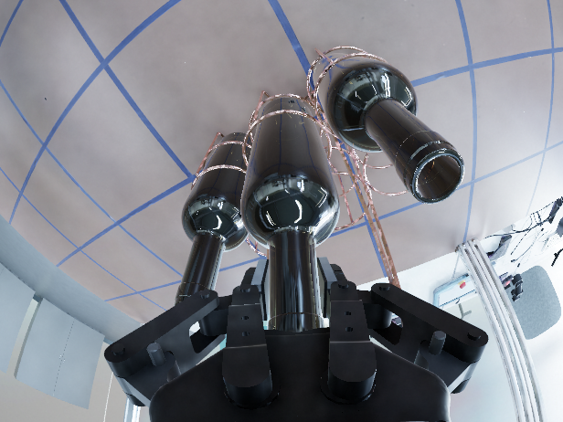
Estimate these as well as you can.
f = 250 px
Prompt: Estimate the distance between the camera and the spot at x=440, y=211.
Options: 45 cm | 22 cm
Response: 45 cm

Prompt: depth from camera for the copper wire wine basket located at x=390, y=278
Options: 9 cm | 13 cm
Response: 13 cm

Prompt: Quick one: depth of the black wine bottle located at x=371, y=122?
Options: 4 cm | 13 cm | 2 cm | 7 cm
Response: 13 cm

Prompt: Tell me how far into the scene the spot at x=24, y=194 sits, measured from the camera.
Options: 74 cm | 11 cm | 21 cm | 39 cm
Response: 39 cm

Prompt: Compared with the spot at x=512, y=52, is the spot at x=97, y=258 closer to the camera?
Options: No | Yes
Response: No

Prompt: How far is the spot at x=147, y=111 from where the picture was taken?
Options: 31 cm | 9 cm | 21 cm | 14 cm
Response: 31 cm

